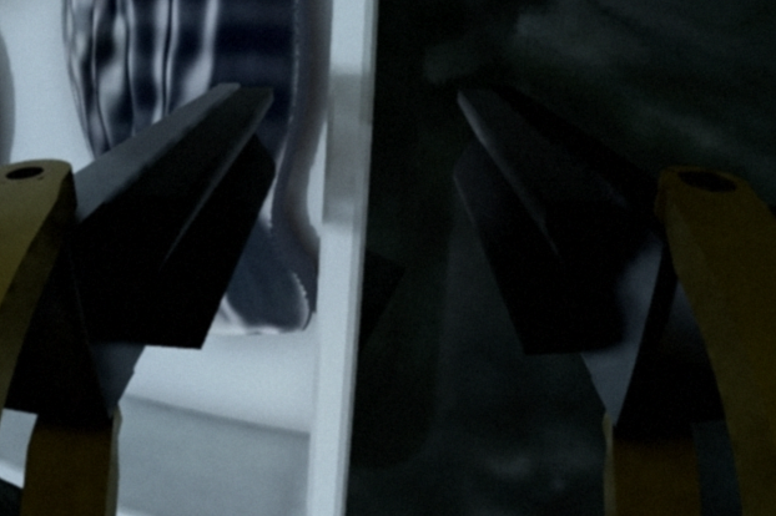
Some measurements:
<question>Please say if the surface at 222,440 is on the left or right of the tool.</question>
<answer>Left.</answer>
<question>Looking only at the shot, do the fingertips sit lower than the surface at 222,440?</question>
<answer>No.</answer>
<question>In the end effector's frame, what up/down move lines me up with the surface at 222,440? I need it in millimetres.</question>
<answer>Down 111 millimetres.</answer>
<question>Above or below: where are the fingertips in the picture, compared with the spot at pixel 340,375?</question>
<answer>Above.</answer>
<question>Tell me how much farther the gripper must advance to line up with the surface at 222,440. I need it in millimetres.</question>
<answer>20 millimetres.</answer>
